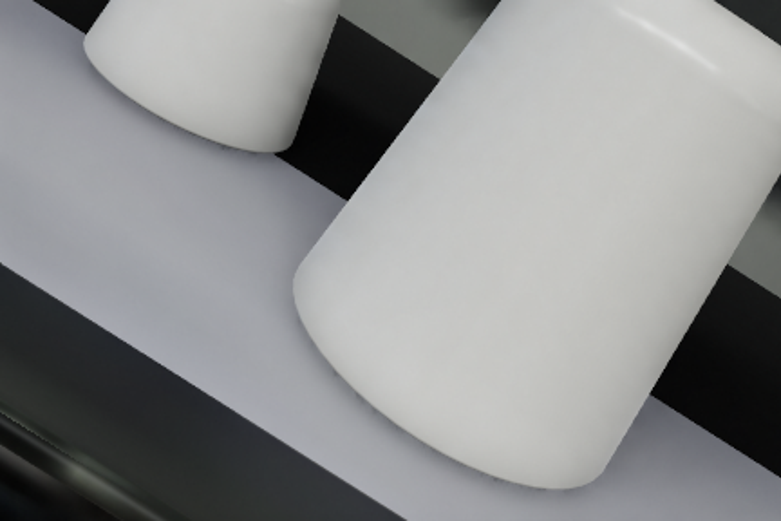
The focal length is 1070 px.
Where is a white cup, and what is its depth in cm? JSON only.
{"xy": [602, 196], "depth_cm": 18.5}
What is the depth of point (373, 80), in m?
0.400
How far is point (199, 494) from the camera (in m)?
0.153
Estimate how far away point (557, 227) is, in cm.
18.7
